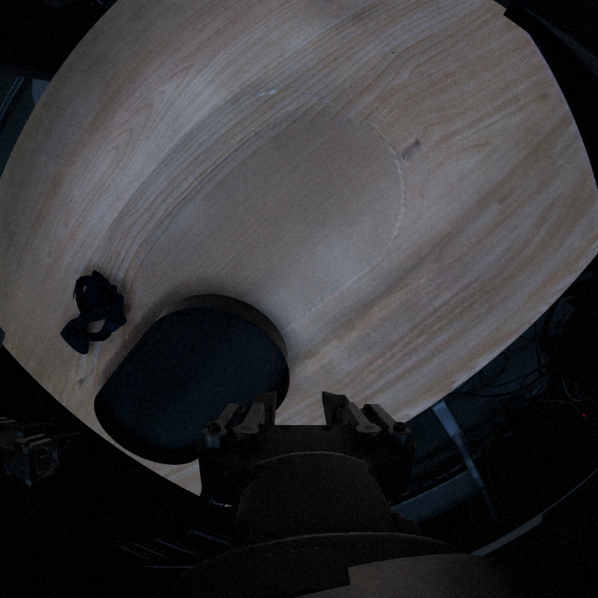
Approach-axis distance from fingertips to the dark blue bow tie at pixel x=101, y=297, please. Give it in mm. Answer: 32 millimeters
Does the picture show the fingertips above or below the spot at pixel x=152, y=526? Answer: above
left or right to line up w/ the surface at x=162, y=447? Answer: left
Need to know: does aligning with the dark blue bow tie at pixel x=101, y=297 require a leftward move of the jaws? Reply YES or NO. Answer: YES
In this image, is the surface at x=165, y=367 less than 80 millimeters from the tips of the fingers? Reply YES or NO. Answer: NO
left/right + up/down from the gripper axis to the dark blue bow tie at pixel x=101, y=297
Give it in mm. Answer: 201 millimeters to the left, then 77 millimeters up
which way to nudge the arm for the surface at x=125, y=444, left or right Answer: left
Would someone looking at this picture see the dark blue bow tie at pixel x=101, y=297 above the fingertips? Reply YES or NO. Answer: YES
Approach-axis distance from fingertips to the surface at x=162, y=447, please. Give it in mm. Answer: 150 millimeters
